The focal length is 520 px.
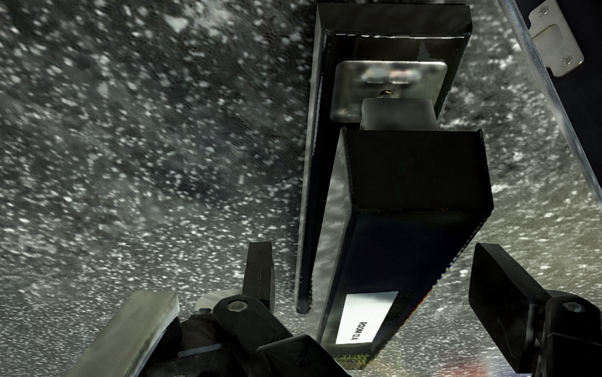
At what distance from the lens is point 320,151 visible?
0.15m

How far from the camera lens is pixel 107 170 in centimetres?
17.5

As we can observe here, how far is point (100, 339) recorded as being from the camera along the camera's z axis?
97 millimetres

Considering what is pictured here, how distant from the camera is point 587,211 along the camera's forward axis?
20.2cm

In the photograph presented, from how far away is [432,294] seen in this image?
0.865ft

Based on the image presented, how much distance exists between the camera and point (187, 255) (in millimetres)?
225

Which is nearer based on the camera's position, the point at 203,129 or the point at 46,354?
the point at 203,129

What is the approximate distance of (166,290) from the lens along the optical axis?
0.25 metres

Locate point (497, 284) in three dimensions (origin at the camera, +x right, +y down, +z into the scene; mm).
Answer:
(55, 27, 146)

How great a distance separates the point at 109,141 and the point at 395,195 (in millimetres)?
102

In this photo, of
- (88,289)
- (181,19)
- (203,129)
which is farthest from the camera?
(88,289)

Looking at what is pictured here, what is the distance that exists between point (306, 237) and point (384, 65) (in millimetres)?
85

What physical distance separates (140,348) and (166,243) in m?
0.12

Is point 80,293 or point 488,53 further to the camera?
point 80,293

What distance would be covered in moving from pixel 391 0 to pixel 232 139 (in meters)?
0.07

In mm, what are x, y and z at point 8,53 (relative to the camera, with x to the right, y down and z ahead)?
(-75, -35, 134)

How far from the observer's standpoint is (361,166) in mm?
101
